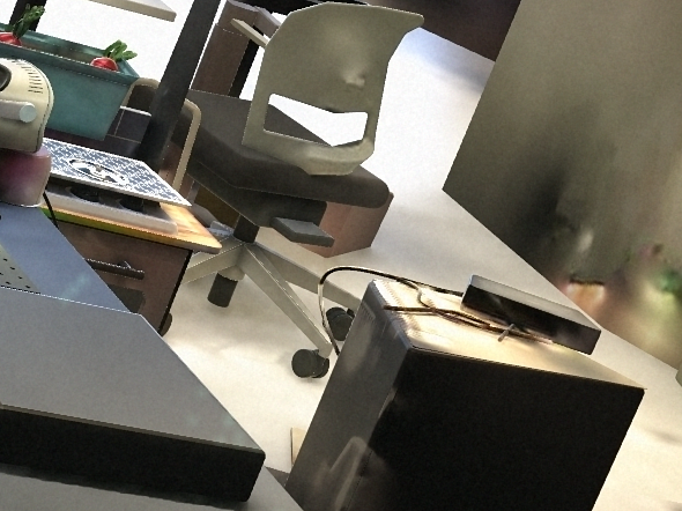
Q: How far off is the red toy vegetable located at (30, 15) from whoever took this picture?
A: 13 ft
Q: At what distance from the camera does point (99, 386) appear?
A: 8 ft
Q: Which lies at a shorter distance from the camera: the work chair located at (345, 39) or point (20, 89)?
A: Point (20, 89)
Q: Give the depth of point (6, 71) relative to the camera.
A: 11 ft
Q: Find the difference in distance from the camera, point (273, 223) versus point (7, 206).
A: 7 ft
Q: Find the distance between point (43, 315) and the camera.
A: 9 ft
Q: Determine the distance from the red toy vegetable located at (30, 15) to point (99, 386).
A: 5 ft
